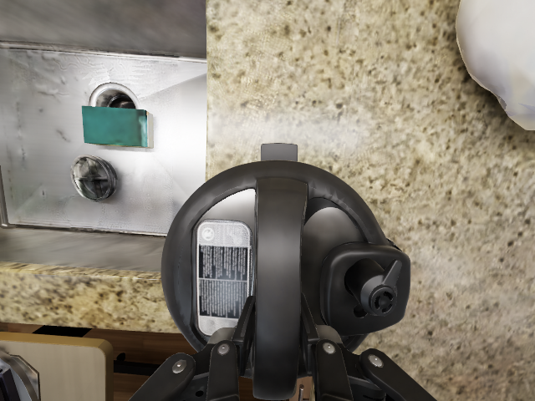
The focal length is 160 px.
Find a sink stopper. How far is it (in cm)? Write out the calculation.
Position in the image: (97, 181)
Edges: (78, 192), (108, 162)
Size in pixels = √((108 - 78)² + (192 - 162)²) = 42 px
Real size ≈ 8.8 cm
Distance from the camera = focal length × real size / size in pixels = 160 × 8.8 / 42 = 33.5 cm
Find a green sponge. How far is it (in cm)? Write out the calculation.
Position in the image: (124, 125)
Edges: (116, 146), (118, 107)
Size in pixels = √((118 - 116)² + (146 - 107)²) = 39 px
Real size ≈ 7.4 cm
Distance from the camera = focal length × real size / size in pixels = 160 × 7.4 / 39 = 30.4 cm
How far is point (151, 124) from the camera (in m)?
0.346
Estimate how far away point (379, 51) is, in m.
0.197
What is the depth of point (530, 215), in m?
0.223
